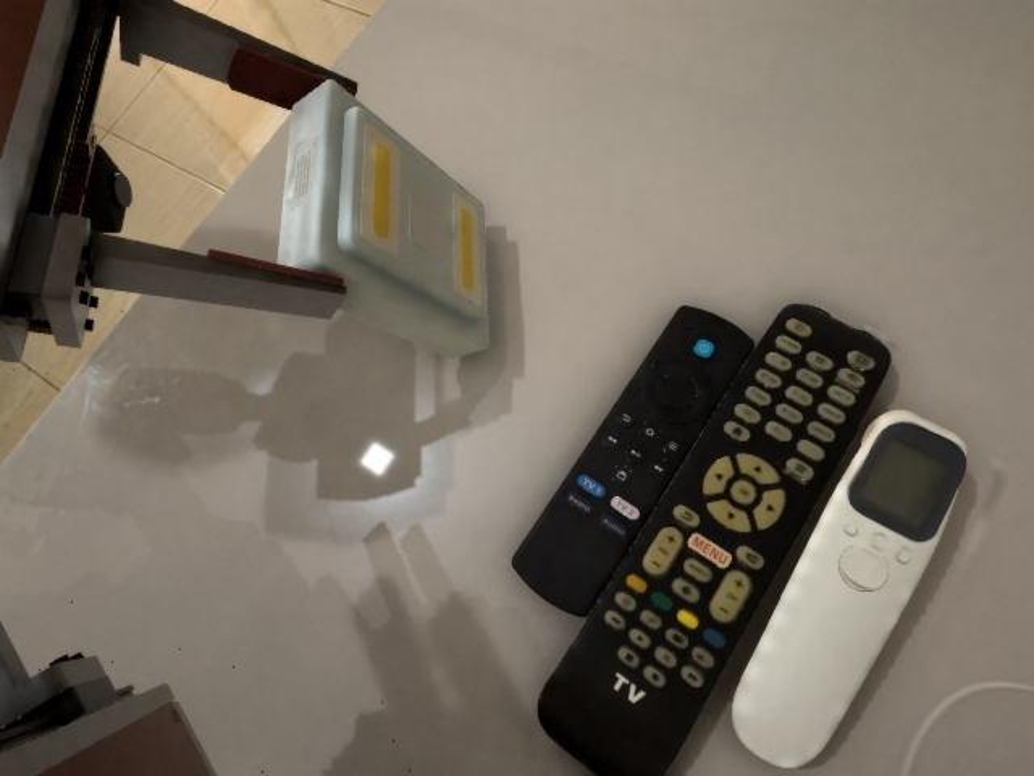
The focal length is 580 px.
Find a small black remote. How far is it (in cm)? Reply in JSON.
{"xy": [585, 516], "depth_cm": 24.2}
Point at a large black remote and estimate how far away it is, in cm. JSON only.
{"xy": [724, 560], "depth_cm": 22.5}
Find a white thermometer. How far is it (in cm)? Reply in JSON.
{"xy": [824, 628], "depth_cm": 20.8}
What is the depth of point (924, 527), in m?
0.207
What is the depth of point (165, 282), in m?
0.183
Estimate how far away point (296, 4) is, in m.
1.514
